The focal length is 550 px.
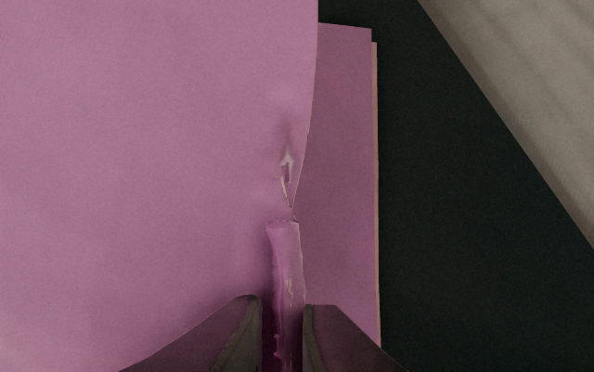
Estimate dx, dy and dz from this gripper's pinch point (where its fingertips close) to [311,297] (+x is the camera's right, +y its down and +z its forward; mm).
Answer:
(9, 26, 161)

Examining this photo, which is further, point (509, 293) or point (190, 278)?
point (509, 293)

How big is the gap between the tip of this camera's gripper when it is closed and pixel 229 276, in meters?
0.013

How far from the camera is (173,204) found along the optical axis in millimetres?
96

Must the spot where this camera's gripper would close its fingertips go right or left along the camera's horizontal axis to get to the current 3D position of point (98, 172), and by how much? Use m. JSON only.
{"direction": "left", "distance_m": 0.031}

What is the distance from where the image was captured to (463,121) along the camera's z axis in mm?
294

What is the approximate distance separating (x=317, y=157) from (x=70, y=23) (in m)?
0.170

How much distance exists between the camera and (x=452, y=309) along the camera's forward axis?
0.927 feet

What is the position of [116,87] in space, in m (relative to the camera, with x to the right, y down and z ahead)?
(-0.031, -0.017, 0.096)

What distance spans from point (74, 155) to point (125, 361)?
1.38 inches

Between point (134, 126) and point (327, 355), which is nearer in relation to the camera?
point (327, 355)

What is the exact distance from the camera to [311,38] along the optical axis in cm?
10.6

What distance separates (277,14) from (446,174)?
202 mm

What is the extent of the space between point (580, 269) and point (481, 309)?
0.071 metres

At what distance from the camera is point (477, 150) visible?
296 mm

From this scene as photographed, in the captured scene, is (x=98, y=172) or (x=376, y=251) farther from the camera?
(x=376, y=251)

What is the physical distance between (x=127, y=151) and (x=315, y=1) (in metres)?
0.046

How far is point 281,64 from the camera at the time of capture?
10.4cm

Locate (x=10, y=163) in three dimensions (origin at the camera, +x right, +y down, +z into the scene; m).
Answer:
(-0.047, -0.004, 0.090)

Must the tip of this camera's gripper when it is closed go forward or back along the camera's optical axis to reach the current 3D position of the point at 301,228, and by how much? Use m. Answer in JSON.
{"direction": "forward", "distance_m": 0.161}

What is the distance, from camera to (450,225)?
286 millimetres

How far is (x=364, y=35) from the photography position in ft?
0.891

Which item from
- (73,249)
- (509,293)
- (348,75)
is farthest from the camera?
(509,293)

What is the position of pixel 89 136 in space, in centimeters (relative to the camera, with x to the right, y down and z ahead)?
(-3.5, -0.8, 9.4)

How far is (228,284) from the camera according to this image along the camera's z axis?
9.6cm

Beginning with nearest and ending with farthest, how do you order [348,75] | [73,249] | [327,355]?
[327,355]
[73,249]
[348,75]
